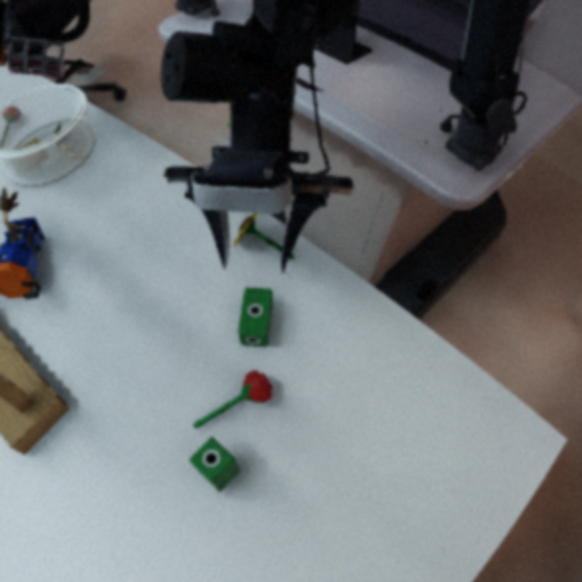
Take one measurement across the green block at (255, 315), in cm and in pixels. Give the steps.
Physical size: about 5.8 cm
Edge pixels: (252, 345), (259, 288)
Size in pixels = sqrt((259 - 252)^2 + (345 - 288)^2) = 57 px
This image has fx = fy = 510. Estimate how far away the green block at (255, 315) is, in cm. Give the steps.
Depth = focal length * physical size / size in pixels = 510 * 5.8 / 57 = 51.9 cm
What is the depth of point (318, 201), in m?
0.428
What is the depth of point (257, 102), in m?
0.396
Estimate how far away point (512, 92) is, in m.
0.486
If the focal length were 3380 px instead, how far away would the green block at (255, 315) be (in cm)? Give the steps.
Depth = focal length * physical size / size in pixels = 3380 * 5.8 / 57 = 343.9 cm
